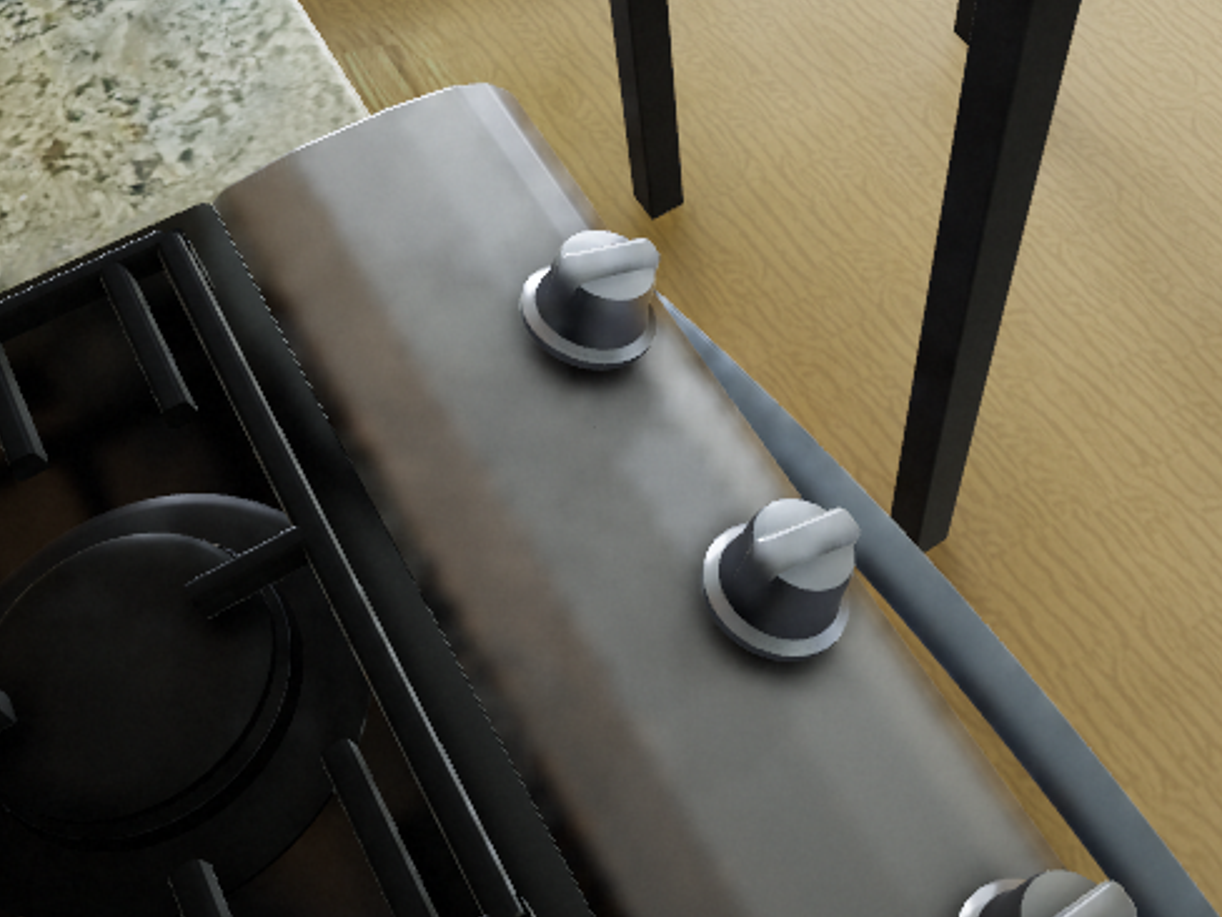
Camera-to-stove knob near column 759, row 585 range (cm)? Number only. 43
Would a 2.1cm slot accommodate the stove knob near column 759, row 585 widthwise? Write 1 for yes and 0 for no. 0
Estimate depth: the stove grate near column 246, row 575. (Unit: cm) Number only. 43
